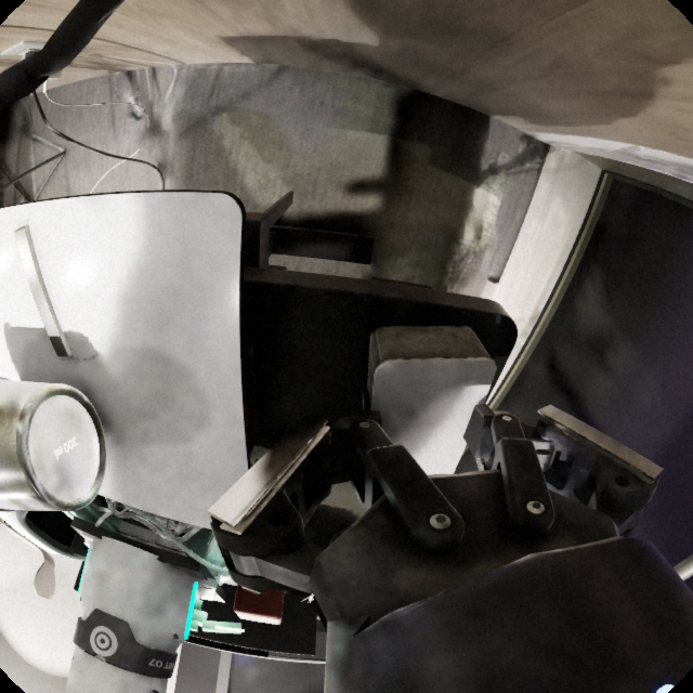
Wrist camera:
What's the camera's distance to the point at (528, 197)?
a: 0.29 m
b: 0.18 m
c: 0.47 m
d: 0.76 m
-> d
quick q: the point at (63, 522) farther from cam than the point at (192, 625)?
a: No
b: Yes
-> b
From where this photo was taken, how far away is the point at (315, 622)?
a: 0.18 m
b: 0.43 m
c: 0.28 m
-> b
